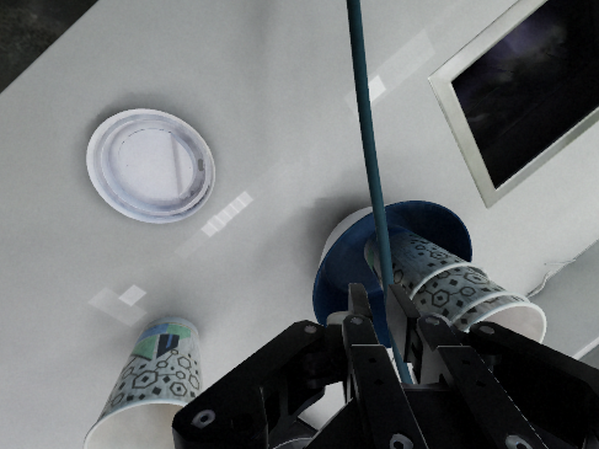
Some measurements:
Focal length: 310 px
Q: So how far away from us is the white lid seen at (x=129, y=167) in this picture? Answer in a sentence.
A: The white lid seen at (x=129, y=167) sits 0.273 m from the camera.
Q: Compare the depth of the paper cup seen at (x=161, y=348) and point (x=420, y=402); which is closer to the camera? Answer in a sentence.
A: When the paper cup seen at (x=161, y=348) and point (x=420, y=402) are compared by distance to the camera, the closer is point (x=420, y=402).
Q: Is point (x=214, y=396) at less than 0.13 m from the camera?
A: yes
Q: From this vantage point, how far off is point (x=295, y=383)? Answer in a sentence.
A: The depth of point (x=295, y=383) is 0.119 m.
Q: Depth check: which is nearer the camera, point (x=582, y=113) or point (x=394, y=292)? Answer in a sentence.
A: Comparing point (x=582, y=113) with point (x=394, y=292), the nearer to the camera is point (x=394, y=292).
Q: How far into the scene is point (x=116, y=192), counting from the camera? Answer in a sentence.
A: Point (x=116, y=192) is at a depth of 0.270 m.
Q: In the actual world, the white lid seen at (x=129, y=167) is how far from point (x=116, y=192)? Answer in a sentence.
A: The distance from the white lid seen at (x=129, y=167) to point (x=116, y=192) is 0.023 m.
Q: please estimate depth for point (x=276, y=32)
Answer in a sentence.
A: From where the picture was taken, point (x=276, y=32) is about 0.257 m away.
